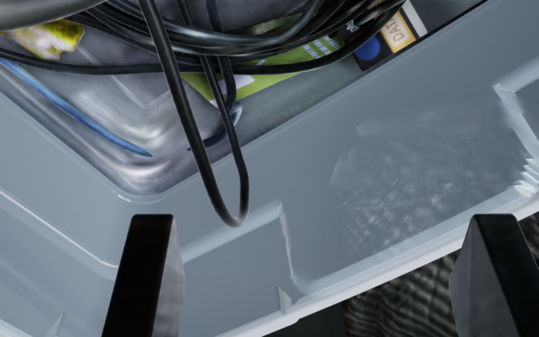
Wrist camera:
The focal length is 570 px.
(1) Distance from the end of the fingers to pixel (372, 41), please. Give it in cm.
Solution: 22.5 cm
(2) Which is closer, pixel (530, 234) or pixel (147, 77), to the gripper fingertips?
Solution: Pixel (530, 234)
